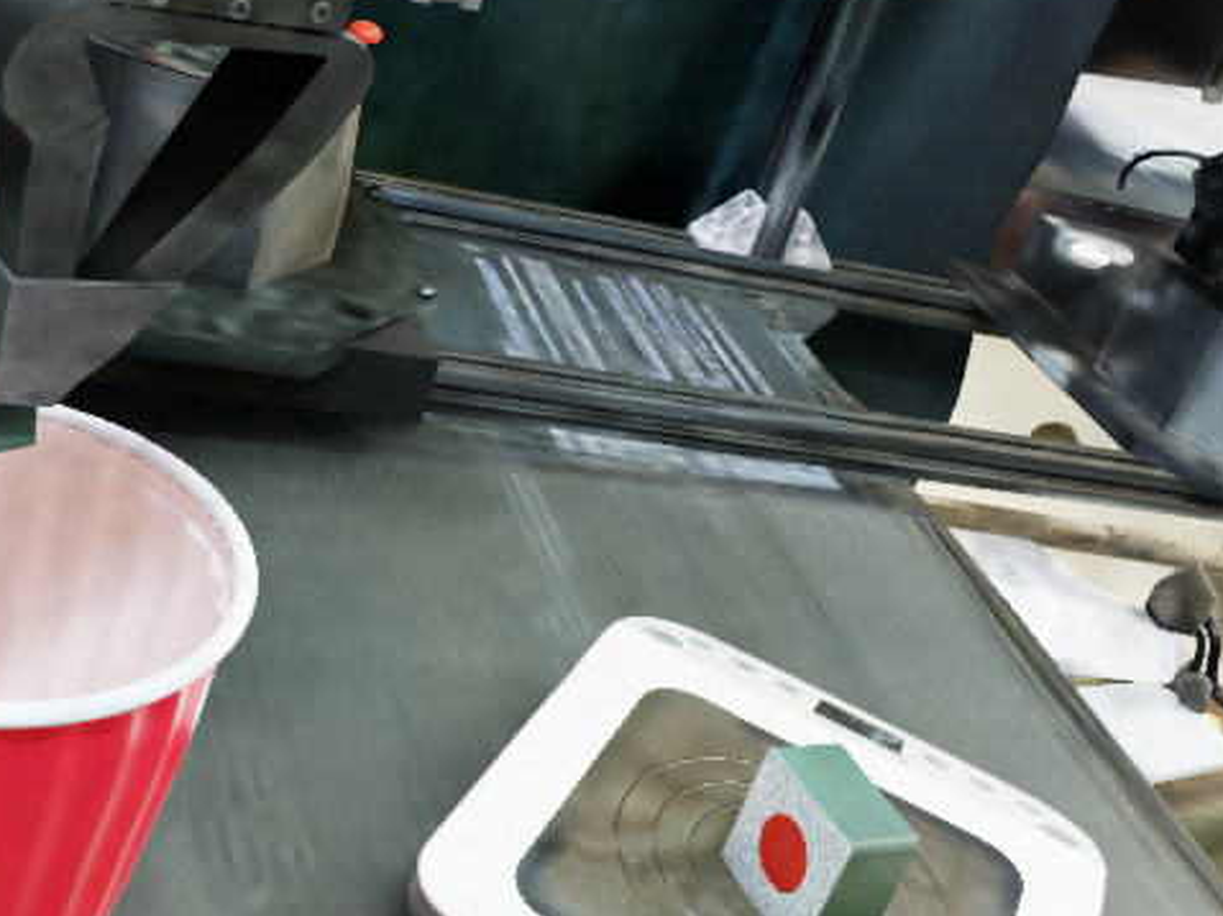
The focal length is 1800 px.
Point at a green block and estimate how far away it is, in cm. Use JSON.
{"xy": [817, 873], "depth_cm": 41.3}
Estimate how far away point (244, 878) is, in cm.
43.4
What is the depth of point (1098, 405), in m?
0.848
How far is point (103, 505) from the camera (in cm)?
36.8
